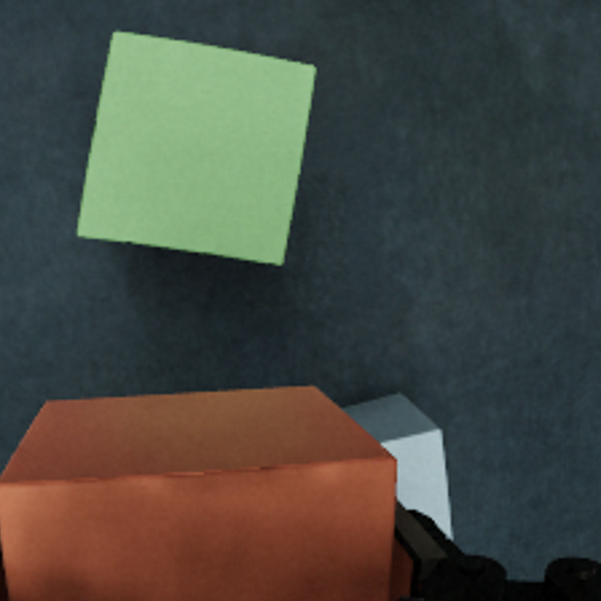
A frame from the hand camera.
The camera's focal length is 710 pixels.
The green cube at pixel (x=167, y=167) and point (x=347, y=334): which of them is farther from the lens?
Point (x=347, y=334).
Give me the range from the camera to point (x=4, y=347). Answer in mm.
353 millimeters.
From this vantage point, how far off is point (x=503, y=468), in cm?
41.8 centimeters.
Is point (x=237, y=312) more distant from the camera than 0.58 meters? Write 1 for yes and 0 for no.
0
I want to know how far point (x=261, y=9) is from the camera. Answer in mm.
358 millimeters.
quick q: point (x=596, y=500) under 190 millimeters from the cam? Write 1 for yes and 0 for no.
0
